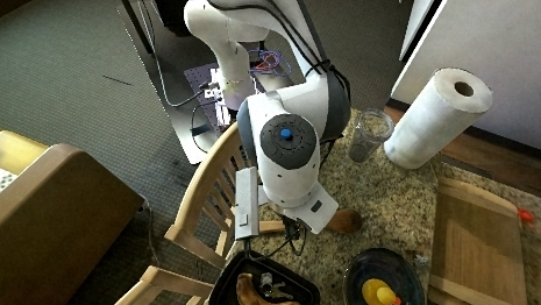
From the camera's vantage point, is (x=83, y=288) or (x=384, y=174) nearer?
(x=384, y=174)

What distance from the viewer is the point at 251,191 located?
0.442 meters

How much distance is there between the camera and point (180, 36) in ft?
4.640

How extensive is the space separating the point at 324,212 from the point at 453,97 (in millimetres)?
413

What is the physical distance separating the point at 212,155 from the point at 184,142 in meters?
0.430

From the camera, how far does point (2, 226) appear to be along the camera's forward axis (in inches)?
37.67

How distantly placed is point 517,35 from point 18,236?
266.4 cm

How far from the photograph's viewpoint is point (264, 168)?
0.302 metres

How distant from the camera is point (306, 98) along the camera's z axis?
361mm

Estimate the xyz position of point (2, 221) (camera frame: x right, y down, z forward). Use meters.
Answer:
(-0.904, 0.246, 0.956)

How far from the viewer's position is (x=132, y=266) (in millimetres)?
1488

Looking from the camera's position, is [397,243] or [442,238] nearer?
[397,243]

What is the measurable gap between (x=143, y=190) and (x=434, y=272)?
67.73 inches

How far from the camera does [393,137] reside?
702mm

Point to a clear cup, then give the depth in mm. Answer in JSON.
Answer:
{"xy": [363, 147], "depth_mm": 654}

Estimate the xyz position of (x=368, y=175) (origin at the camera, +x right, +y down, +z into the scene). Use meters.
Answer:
(0.308, 0.073, 0.714)

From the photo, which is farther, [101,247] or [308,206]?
[101,247]

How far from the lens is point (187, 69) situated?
128.3 centimetres
